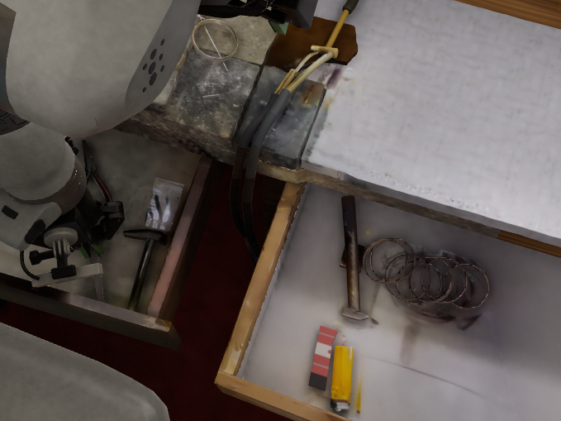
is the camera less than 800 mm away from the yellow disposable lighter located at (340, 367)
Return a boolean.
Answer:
False
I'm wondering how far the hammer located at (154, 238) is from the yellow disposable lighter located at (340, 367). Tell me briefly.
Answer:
That's roughly 319 mm.
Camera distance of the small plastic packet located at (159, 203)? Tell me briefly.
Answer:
I'd say 1236 mm.
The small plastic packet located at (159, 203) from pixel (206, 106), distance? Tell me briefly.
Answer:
I'd say 207 mm.
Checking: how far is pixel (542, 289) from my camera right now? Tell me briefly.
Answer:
Roughly 1135 mm.
